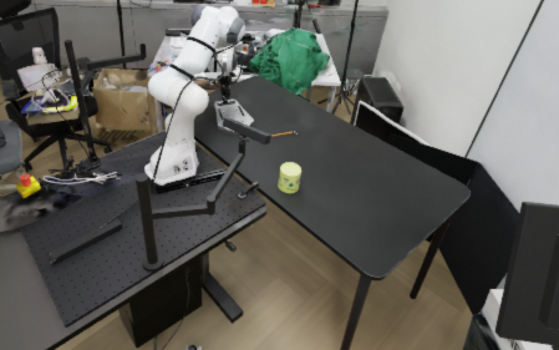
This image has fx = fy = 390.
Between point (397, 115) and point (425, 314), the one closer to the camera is point (425, 314).
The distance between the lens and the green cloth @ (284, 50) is 2.36 metres.
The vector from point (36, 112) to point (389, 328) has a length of 2.30 metres.
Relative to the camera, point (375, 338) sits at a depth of 2.12 metres.
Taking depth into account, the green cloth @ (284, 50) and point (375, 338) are 1.60 metres apart.
